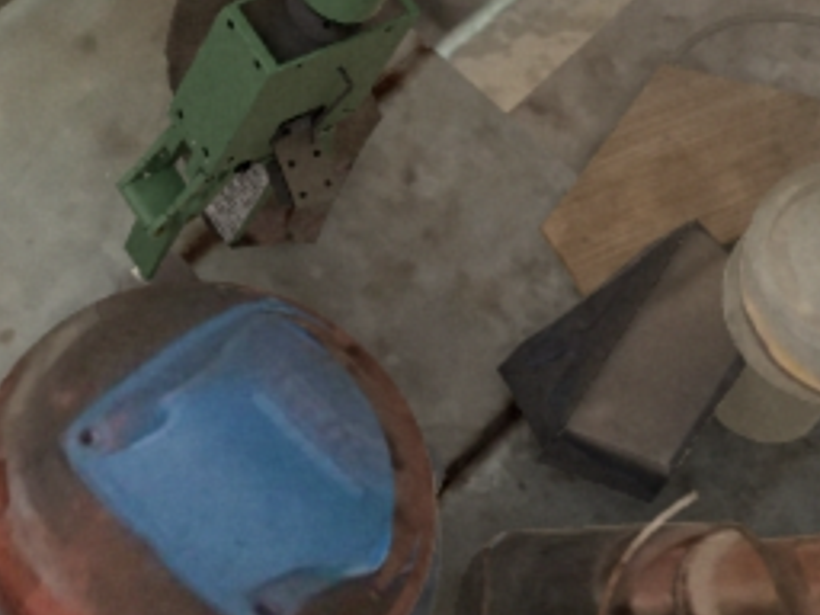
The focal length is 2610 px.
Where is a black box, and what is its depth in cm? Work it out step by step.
Location: (648, 405)
Endpoints: (586, 296), (695, 438)
Apparent size = √((695 - 586)² + (438 - 296)²) = 179 px
Actual size ≈ 10.0 cm
Distance = focal length · actual size / apparent size = 2610 · 10.0 / 179 = 145.8 cm
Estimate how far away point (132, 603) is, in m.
1.252
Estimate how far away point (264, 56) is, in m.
1.191
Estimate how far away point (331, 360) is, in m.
1.333
